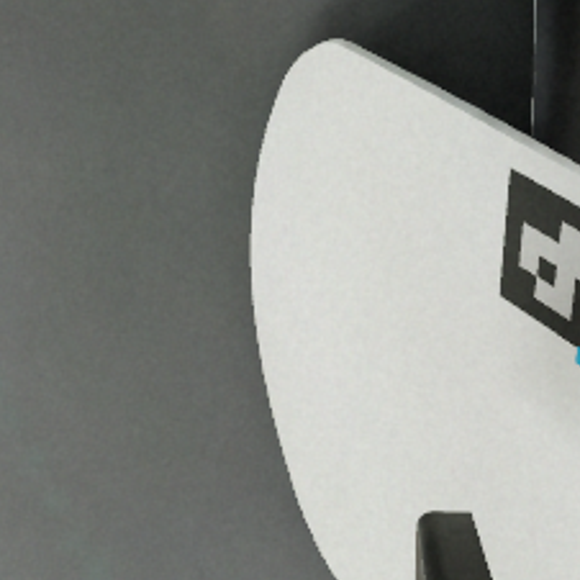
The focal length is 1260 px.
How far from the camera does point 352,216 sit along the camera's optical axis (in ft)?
0.673

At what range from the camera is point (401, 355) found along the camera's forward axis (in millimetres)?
207

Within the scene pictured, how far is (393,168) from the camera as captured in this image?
191 millimetres

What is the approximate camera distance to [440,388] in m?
0.200

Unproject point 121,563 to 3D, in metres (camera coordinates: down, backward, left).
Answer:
(0.072, -0.333, 0.044)

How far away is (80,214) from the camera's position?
0.280 m

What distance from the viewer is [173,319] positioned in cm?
27.3

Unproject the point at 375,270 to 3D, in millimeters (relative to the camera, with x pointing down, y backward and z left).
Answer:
(-3, -205, -14)

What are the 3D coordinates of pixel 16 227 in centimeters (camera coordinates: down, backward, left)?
(-1.5, -29.9, 6.4)

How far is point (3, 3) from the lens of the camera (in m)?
0.267

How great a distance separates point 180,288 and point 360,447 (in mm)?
59

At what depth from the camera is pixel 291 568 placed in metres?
0.282

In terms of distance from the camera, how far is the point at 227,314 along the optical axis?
0.854ft
